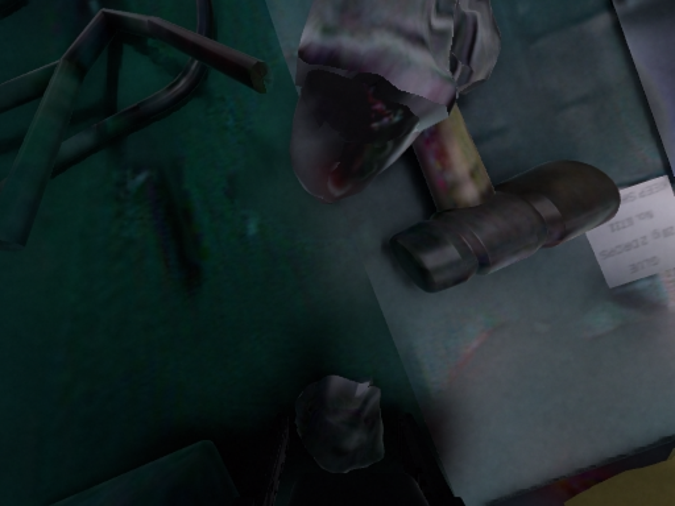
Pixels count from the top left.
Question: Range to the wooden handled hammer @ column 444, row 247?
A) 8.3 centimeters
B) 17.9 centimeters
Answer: A

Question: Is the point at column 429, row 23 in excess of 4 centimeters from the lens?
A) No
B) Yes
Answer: B

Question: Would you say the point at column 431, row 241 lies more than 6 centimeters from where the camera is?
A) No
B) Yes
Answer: B

